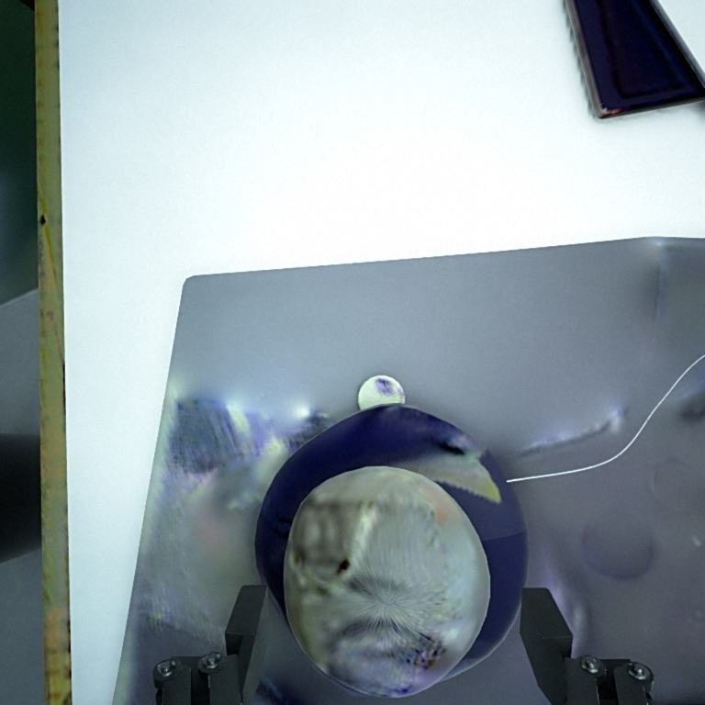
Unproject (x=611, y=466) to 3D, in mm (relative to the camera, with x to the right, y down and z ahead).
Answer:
(112, 50, 264)

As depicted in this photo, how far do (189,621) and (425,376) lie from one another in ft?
0.48

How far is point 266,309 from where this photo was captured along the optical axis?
276 mm

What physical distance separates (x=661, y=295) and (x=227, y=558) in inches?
8.82

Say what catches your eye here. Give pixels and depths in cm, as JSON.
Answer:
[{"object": "dark flat block", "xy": [631, 66], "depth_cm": 28.2}, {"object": "small disc", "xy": [374, 392], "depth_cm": 26.6}]

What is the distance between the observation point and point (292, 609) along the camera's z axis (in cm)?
20.1

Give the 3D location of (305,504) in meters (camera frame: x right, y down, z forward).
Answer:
(-0.016, 0.053, 0.213)

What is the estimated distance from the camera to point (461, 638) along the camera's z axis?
0.639 ft

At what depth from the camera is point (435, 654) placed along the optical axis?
19.1 cm

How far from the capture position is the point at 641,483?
0.26 metres

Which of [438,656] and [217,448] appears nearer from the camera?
[438,656]

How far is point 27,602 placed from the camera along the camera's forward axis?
0.70 m

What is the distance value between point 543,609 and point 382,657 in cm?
5.6

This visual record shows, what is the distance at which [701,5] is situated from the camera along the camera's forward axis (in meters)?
0.28

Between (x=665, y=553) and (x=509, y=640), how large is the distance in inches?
2.99

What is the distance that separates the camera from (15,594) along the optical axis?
0.70 meters
